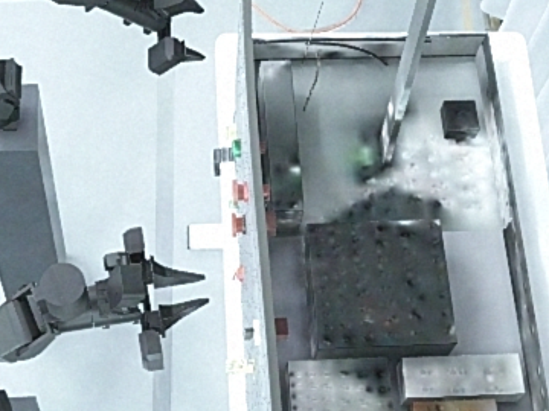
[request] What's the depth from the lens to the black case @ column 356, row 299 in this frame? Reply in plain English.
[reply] In camera coordinates, the black case @ column 356, row 299 has a depth of 2.05 meters.
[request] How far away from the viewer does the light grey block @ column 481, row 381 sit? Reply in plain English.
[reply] From the lens, the light grey block @ column 481, row 381 is about 2.04 meters away.
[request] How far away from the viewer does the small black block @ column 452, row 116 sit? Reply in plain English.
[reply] The picture puts the small black block @ column 452, row 116 at a depth of 2.26 meters.
